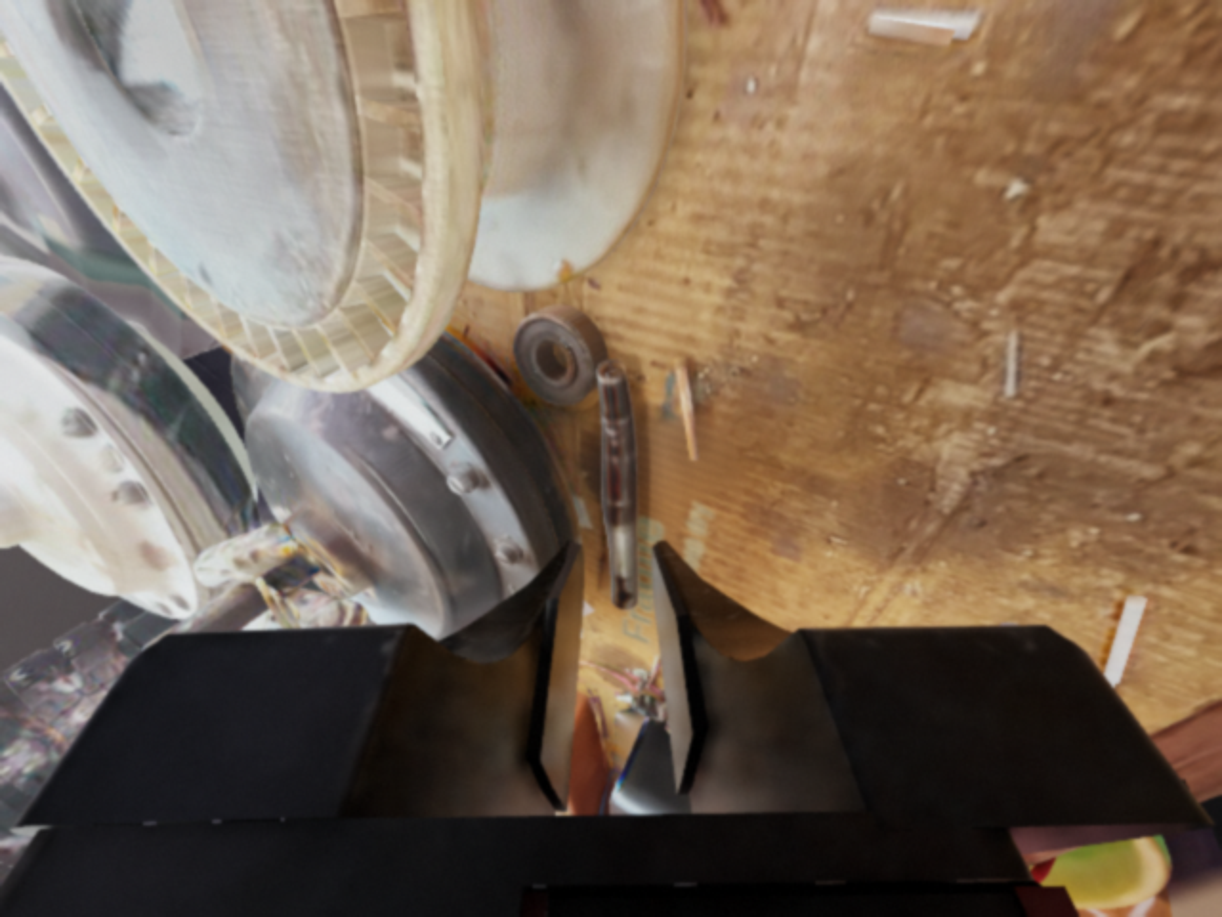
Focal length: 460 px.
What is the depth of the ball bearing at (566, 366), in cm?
15.9
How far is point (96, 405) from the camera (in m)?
0.16
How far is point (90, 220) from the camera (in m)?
0.18
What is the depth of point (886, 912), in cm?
2.5
